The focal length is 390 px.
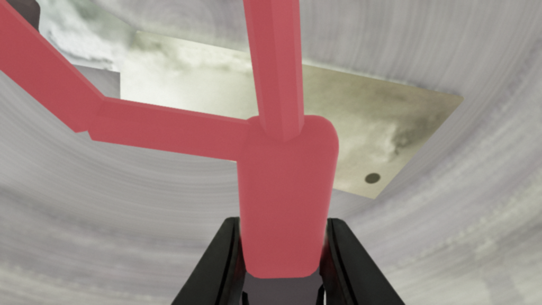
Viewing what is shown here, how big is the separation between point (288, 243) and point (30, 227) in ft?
0.814

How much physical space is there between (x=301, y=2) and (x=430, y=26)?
61 millimetres

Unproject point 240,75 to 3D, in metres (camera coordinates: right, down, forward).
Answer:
(-0.015, -0.038, 0.191)

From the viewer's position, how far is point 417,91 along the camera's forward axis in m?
0.202

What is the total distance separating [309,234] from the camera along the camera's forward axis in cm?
7.4

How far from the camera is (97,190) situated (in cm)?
25.5

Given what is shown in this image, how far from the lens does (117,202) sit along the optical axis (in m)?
0.263

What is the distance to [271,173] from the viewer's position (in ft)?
0.204

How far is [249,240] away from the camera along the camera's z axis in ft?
0.248

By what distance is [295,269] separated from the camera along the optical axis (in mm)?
82

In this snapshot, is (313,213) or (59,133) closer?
(313,213)

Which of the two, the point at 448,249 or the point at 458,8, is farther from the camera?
the point at 448,249

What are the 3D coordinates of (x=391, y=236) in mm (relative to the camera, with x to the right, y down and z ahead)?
(79, 55, 256)

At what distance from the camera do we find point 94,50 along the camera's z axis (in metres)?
0.180

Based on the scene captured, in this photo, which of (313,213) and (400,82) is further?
(400,82)
